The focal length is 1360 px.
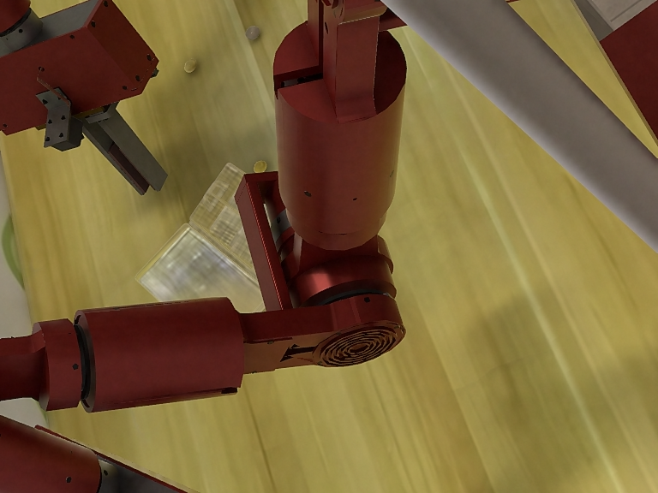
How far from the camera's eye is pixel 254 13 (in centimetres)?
131.2

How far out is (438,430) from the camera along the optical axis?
1000 mm

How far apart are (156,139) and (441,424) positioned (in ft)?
1.553

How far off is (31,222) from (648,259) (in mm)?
691

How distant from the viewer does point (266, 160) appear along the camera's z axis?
122.1cm

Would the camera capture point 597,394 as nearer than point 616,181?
No

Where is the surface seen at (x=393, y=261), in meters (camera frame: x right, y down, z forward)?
(0.052, 0.012, 1.088)

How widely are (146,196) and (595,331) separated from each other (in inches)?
20.20

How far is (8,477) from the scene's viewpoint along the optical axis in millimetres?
745

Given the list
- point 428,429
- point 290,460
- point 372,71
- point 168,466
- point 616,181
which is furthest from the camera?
point 168,466

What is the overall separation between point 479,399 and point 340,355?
0.180 m

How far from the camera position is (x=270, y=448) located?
1089 mm

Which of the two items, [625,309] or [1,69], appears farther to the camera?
[1,69]

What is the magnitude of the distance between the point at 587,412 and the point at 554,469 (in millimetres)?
45

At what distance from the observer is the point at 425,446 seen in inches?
39.42

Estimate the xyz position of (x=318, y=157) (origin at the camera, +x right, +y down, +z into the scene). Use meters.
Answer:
(-0.005, -0.045, 0.687)

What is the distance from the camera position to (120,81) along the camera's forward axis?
1.098m

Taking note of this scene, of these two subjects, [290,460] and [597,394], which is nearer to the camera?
[597,394]

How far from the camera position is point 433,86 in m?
1.135

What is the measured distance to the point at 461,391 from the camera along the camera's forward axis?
39.41 inches

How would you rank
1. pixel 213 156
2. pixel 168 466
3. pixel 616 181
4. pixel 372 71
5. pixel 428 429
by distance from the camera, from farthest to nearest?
1. pixel 213 156
2. pixel 168 466
3. pixel 428 429
4. pixel 372 71
5. pixel 616 181

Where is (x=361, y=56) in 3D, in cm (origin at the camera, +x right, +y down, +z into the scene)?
(1.5, -8.7, 62.3)

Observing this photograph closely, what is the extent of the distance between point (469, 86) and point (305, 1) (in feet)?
0.769
